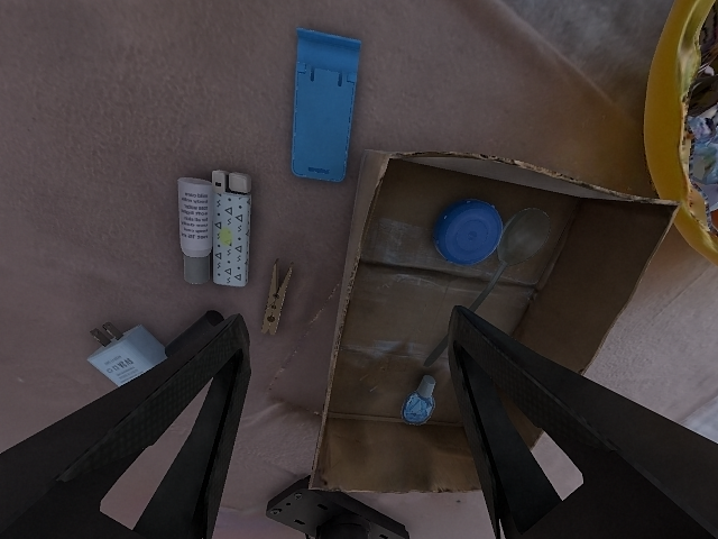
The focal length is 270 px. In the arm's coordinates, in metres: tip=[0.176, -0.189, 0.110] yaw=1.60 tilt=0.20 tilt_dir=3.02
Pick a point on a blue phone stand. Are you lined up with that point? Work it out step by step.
Blue phone stand: at (330, 75)
Where the gripper would land: (341, 234)
Gap right in the picture: about -0.002 m
Gap up in the picture: about 0.100 m
Picture right, in the arm's axes = (cos(yaw), sin(yaw)) = (cos(1.60), sin(1.60)) = (-0.029, 1.000)
Picture up, in the arm's axes = (-sin(yaw), cos(yaw)) = (-1.000, -0.029)
Move = gap right * picture right + gap up * picture up = -0.002 * (-0.029, 1.000) + 0.100 * (-1.000, -0.029) = (-0.100, -0.005) m
New position = tip + move = (0.176, -0.189) + (-0.100, -0.005) = (0.076, -0.194) m
Length of the move = sqrt((-0.100)^2 + (-0.005)^2) = 0.100 m
Lined up (within 0.02 m)? 0.100 >= 0.02, so no
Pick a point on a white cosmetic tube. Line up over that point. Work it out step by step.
White cosmetic tube: at (192, 218)
Where the gripper would land: (341, 234)
Gap right in the picture: about -0.096 m
Gap up in the picture: about 0.020 m
Picture right, in the arm's axes = (cos(yaw), sin(yaw)) = (cos(1.60), sin(1.60)) = (-0.029, 1.000)
Picture up, in the arm's axes = (-sin(yaw), cos(yaw)) = (-1.000, -0.029)
Move = gap right * picture right + gap up * picture up = -0.096 * (-0.029, 1.000) + 0.020 * (-1.000, -0.029) = (-0.017, -0.097) m
New position = tip + move = (0.176, -0.189) + (-0.017, -0.097) = (0.159, -0.286) m
Length of the move = sqrt((-0.017)^2 + (-0.097)^2) = 0.098 m
Lined up already (within 0.02 m)? 0.098 >= 0.02, so no
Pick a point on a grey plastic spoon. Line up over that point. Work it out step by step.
Grey plastic spoon: at (513, 243)
Where the gripper would land: (341, 234)
Gap right in the picture: about 0.138 m
Gap up in the picture: about -0.012 m
Picture right, in the arm's axes = (cos(yaw), sin(yaw)) = (cos(1.60), sin(1.60)) = (-0.029, 1.000)
Picture up, in the arm's axes = (-sin(yaw), cos(yaw)) = (-1.000, -0.029)
Move = gap right * picture right + gap up * picture up = 0.138 * (-0.029, 1.000) + (-0.012) * (-1.000, -0.029) = (0.008, 0.138) m
New position = tip + move = (0.176, -0.189) + (0.008, 0.138) = (0.184, -0.051) m
Length of the move = sqrt(0.008^2 + 0.138^2) = 0.138 m
Lined up already (within 0.02 m)? 0.138 >= 0.02, so no
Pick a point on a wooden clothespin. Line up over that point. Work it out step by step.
Wooden clothespin: at (272, 305)
Where the gripper would land: (341, 234)
Gap right in the picture: about -0.059 m
Gap up in the picture: about -0.054 m
Picture right, in the arm's axes = (cos(yaw), sin(yaw)) = (cos(1.60), sin(1.60)) = (-0.029, 1.000)
Picture up, in the arm's axes = (-sin(yaw), cos(yaw)) = (-1.000, -0.029)
Move = gap right * picture right + gap up * picture up = -0.059 * (-0.029, 1.000) + (-0.054) * (-1.000, -0.029) = (0.056, -0.057) m
New position = tip + move = (0.176, -0.189) + (0.056, -0.057) = (0.232, -0.246) m
Length of the move = sqrt(0.056^2 + (-0.057)^2) = 0.080 m
Lined up already (within 0.02 m)? 0.080 >= 0.02, so no
